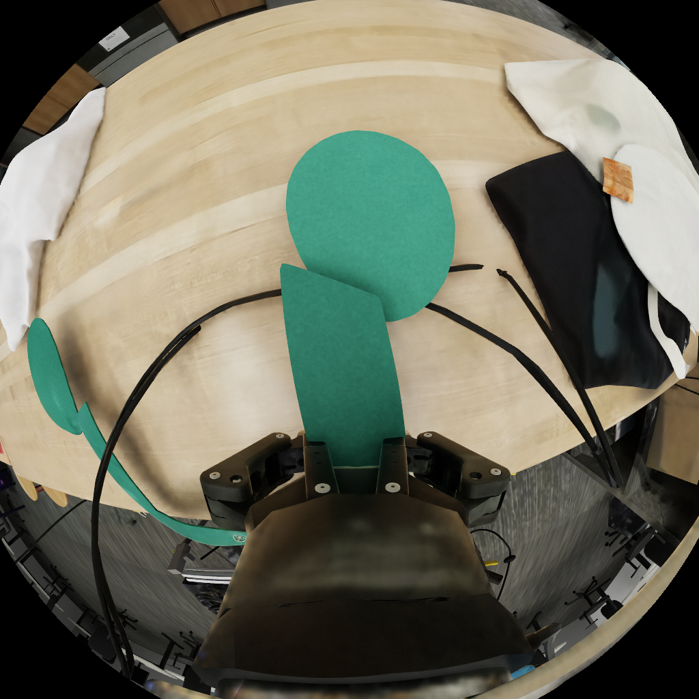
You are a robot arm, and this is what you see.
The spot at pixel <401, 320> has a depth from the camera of 19.5 centimeters.
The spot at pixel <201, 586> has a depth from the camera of 38.0 centimeters.
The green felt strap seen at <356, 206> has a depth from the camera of 14.8 centimeters.
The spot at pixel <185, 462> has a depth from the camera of 21.7 centimeters.
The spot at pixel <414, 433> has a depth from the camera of 20.9 centimeters.
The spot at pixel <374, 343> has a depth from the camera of 13.6 centimeters.
